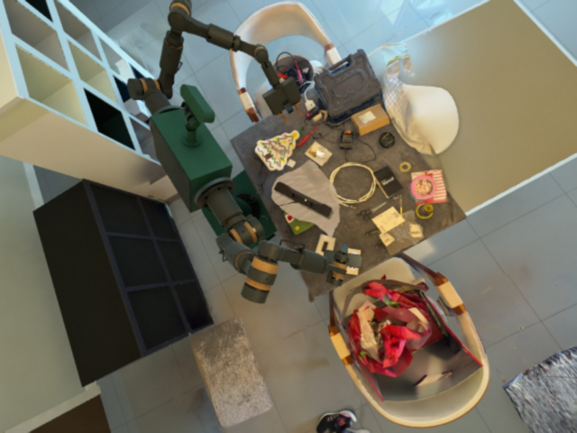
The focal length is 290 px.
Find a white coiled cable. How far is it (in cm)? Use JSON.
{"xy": [332, 180], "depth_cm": 136.8}
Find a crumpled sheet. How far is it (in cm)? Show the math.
Position in the image: (298, 180)
Edge pixels: (280, 176), (338, 210)
Apparent size = sqrt((338 - 280)^2 + (210 - 176)^2) = 67 px
Physical size: about 33.5 cm
Distance from the camera = focal length * physical size / apparent size = 290 * 33.5 / 67 = 145.0 cm
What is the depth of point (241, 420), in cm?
202.9
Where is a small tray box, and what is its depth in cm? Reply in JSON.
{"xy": [321, 161], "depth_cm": 140.7}
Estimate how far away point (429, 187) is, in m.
1.243
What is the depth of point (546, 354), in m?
1.715
